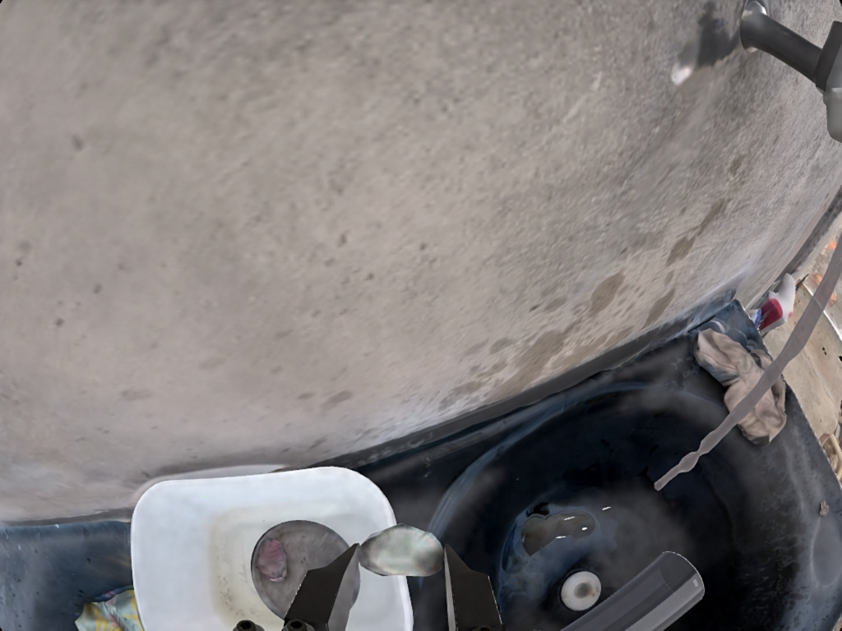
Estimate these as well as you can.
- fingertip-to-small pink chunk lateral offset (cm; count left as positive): 10.9
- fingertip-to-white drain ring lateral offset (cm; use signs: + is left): -22.9
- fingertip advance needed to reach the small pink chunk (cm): 9.5
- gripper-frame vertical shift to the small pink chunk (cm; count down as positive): 9.4
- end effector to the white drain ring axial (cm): 24.7
